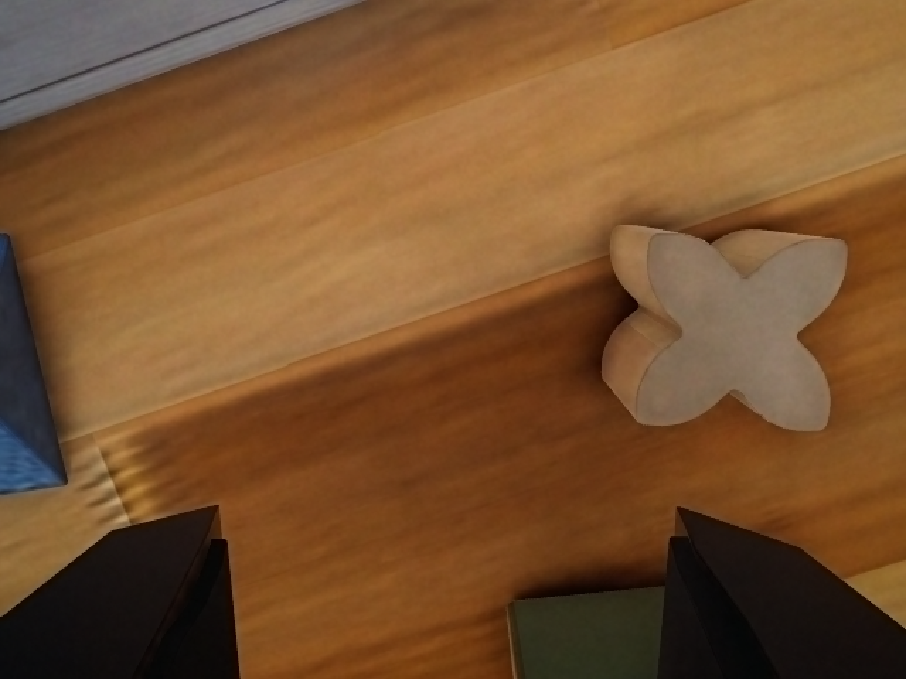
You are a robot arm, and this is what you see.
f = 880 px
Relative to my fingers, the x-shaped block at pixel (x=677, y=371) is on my right.
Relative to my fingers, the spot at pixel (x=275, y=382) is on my left.
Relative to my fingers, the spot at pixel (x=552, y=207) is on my right.
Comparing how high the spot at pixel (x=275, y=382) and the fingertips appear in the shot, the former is higher.
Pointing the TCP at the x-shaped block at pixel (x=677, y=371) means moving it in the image up.
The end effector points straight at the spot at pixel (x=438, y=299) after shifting 0.3 centimetres to the left and 1.6 centimetres up.
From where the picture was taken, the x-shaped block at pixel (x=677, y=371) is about 10.8 centimetres away.
